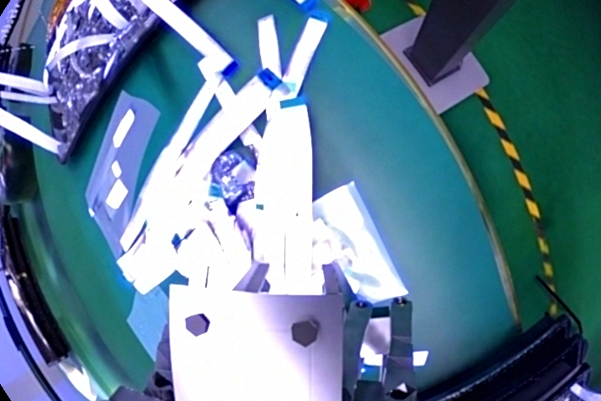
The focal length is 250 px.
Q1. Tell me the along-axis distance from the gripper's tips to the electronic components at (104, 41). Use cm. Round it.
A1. I'd say 4 cm.

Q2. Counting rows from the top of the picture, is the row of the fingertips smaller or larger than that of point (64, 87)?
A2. The row number is larger for the fingertips.

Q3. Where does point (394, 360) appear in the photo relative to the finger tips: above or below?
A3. Point (394, 360) appears below the finger tips in the photo.

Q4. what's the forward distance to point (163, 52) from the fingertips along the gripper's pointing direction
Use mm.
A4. Approximately 47 mm.

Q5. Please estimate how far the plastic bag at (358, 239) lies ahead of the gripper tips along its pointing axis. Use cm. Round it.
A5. Approx. 1 cm.

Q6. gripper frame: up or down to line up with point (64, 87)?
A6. Shift up.

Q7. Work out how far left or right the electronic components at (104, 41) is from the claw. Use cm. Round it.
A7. About 24 cm left.

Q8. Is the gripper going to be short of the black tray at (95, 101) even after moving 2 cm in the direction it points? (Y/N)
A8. Y

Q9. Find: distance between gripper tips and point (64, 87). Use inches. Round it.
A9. Looks like 17 in.

